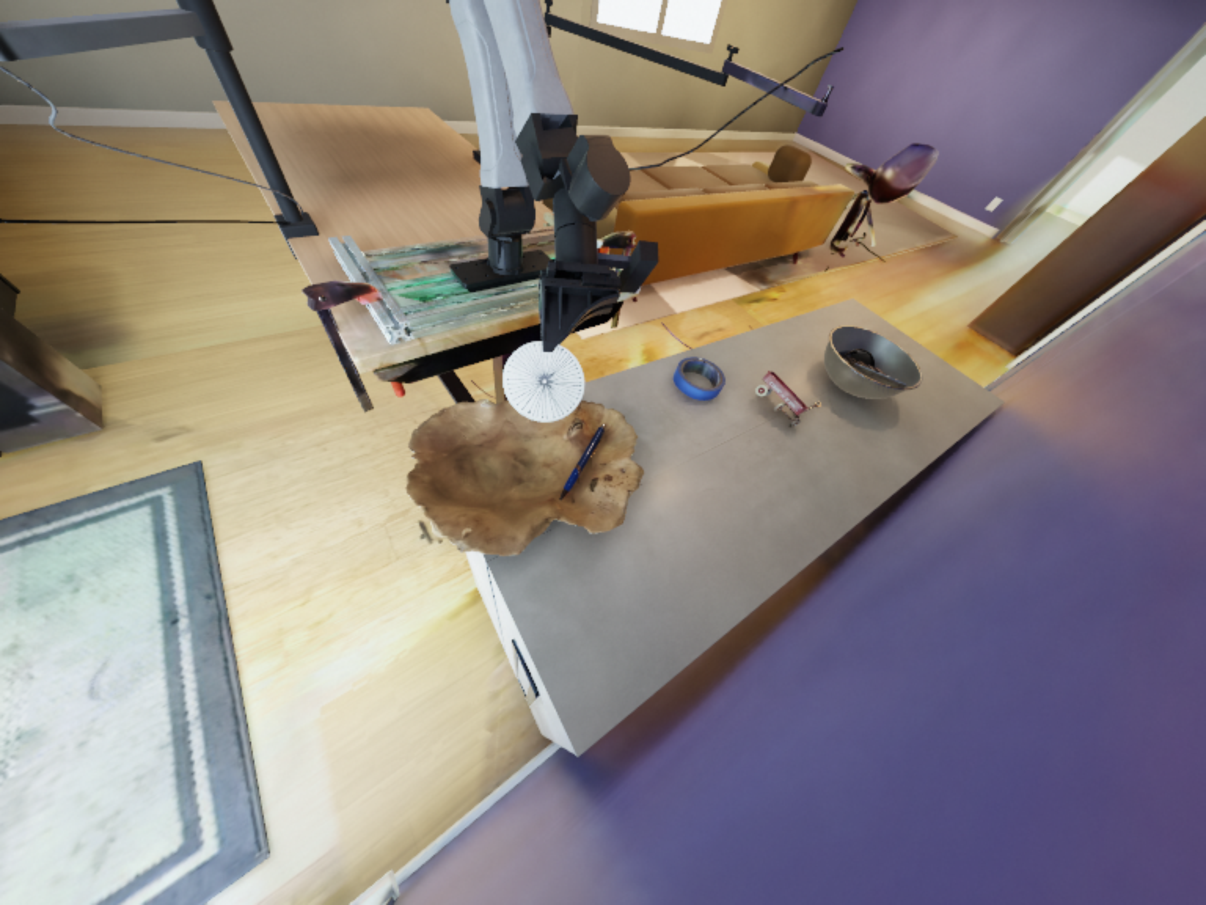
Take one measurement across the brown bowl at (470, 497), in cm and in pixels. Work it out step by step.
Actual size ≈ 29.4 cm
Edge pixels: (406, 476), (640, 479)
Size in the image = √((640 − 406)² + (479 − 476)²) = 234 px
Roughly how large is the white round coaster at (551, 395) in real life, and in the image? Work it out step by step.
Actual size ≈ 10.3 cm
Edge pixels: (502, 381), (583, 381)
Size in the image = 583 − 502 = 81 px
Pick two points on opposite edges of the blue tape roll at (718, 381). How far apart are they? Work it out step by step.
Actual size ≈ 9.1 cm
Edge pixels: (677, 367), (720, 389)
Size in the image = √((720 − 677)² + (389 − 367)²) = 48 px
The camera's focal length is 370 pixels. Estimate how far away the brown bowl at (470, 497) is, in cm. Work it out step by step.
Distance from the camera = focal length × actual size / size in the image = 370 × 29.4 / 234 = 46.5 cm
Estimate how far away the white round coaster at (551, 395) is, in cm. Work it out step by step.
Distance from the camera = focal length × actual size / size in the image = 370 × 10.3 / 81 = 47.0 cm
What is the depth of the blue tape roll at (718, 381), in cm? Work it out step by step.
Distance from the camera = focal length × actual size / size in the image = 370 × 9.1 / 48 = 70.1 cm
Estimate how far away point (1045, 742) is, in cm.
11.6
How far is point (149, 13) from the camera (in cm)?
46.8
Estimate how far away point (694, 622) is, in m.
0.45
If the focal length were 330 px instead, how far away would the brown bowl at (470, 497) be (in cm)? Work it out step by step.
Distance from the camera = focal length × actual size / size in the image = 330 × 29.4 / 234 = 41.5 cm
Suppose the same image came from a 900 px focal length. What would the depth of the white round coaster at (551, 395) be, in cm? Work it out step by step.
Distance from the camera = focal length × actual size / size in the image = 900 × 10.3 / 81 = 114.4 cm
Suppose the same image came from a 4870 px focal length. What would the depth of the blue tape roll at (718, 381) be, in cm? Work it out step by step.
Distance from the camera = focal length × actual size / size in the image = 4870 × 9.1 / 48 = 923.3 cm
